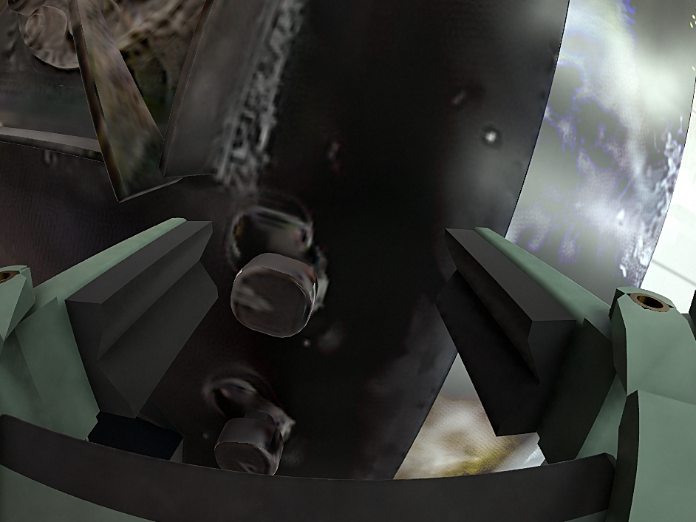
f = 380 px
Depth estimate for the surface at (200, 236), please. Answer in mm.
84 millimetres
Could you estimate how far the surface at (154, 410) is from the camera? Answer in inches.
8.2 inches
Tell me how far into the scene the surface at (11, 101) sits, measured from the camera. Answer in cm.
15.9 centimetres
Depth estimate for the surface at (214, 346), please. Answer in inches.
7.6 inches
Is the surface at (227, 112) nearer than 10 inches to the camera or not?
yep
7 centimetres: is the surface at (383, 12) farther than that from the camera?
yep
